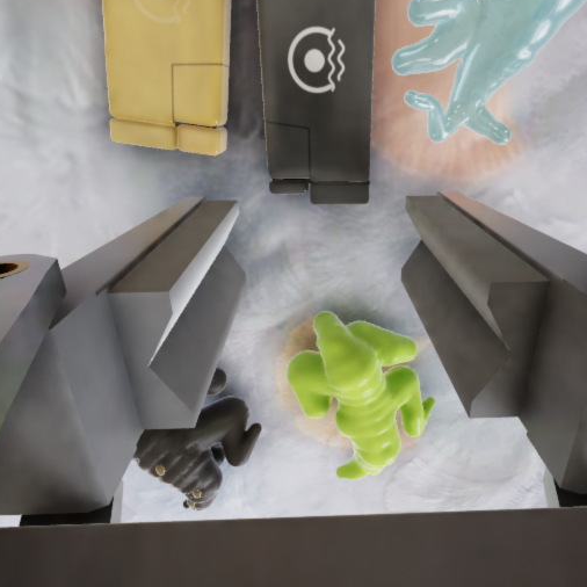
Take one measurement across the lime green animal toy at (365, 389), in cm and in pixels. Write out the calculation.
Real size ≈ 4.4 cm
Edges: (324, 310), (399, 452)
Size in pixels = √((399 − 324)² + (452 − 310)²) = 161 px
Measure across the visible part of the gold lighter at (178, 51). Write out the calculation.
Real size ≈ 2.5 cm
Edges: (105, 51), (229, 51)
Size in pixels = 229 − 105 = 124 px
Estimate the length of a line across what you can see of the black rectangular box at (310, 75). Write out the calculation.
Real size ≈ 2.4 cm
Edges: (261, 75), (373, 75)
Size in pixels = 373 − 261 = 112 px
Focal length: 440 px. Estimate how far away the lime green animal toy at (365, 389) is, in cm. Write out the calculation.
Distance from the camera = focal length × real size ÷ size in pixels = 440 × 4.4 ÷ 161 = 12.0 cm
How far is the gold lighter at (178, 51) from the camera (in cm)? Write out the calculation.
Distance from the camera = focal length × real size ÷ size in pixels = 440 × 2.5 ÷ 124 = 8.9 cm
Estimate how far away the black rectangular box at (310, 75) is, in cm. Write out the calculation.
Distance from the camera = focal length × real size ÷ size in pixels = 440 × 2.4 ÷ 112 = 9.4 cm
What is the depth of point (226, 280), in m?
0.098
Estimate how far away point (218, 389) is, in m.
0.130
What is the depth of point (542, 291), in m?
0.055
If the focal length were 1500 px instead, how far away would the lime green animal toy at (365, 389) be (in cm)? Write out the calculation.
Distance from the camera = focal length × real size ÷ size in pixels = 1500 × 4.4 ÷ 161 = 41.0 cm
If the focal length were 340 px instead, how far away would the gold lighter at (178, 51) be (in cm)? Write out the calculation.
Distance from the camera = focal length × real size ÷ size in pixels = 340 × 2.5 ÷ 124 = 6.9 cm
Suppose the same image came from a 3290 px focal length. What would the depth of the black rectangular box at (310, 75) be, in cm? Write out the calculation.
Distance from the camera = focal length × real size ÷ size in pixels = 3290 × 2.4 ÷ 112 = 70.5 cm
